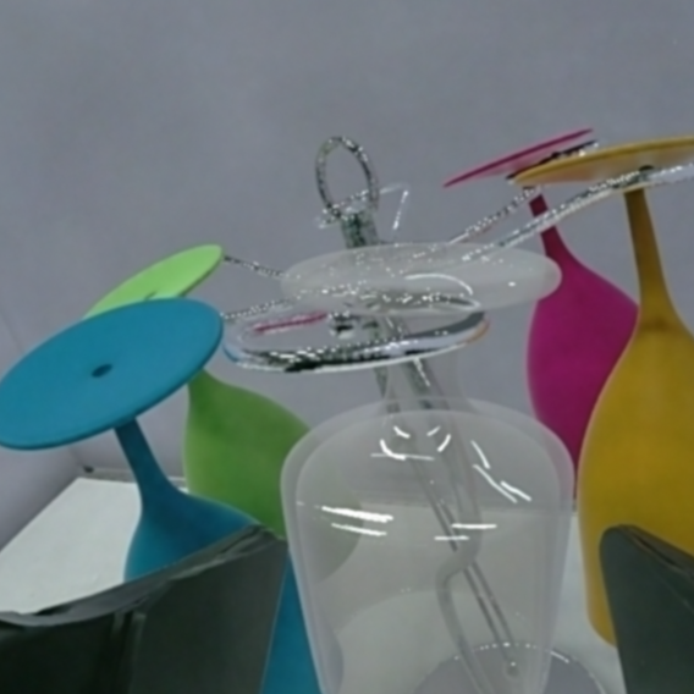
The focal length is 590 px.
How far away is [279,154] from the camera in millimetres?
531

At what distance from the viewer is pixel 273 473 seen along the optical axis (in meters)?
0.273

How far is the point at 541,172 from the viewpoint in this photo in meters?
0.161

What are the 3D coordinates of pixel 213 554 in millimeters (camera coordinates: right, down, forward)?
(-29, 42, 117)

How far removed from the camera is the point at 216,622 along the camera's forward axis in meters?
0.103

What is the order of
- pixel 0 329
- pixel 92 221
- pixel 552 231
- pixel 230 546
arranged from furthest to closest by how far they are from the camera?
pixel 0 329 → pixel 92 221 → pixel 552 231 → pixel 230 546

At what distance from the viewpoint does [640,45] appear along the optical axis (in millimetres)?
349

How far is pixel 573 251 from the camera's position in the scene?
44.5cm

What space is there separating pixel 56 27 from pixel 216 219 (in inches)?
12.67

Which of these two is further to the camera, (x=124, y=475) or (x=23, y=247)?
(x=124, y=475)

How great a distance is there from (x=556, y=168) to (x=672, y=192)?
0.299m

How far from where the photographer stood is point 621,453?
0.170 metres

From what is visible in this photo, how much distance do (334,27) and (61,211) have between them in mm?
448

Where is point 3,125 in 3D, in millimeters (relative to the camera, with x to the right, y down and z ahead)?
(-470, -317, 691)

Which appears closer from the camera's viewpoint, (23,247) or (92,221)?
(92,221)

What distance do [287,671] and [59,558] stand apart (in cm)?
68.5

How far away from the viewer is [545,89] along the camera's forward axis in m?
0.398
